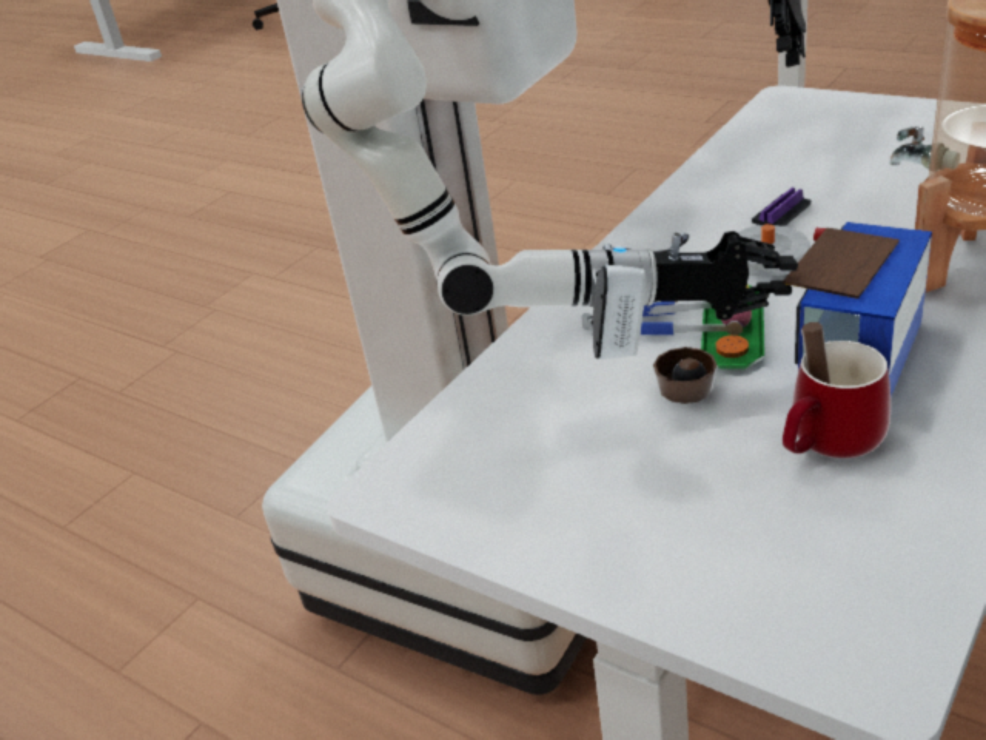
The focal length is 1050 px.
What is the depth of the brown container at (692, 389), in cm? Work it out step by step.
Actual size ≈ 6.1 cm
Opposite edges: (656, 375), (714, 375)
Size in the image = 714 - 656 = 58 px
Depth = focal length · actual size / size in the image = 1050 · 6.1 / 58 = 110.4 cm
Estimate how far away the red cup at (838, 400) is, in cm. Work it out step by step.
Actual size ≈ 11.6 cm
Opposite edges: (833, 457), (844, 341)
Size in the image = √((844 - 833)² + (457 - 341)²) = 117 px
Depth = focal length · actual size / size in the image = 1050 · 11.6 / 117 = 104.1 cm
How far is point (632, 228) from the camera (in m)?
1.465
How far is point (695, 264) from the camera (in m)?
1.045
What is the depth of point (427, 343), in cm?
155.1
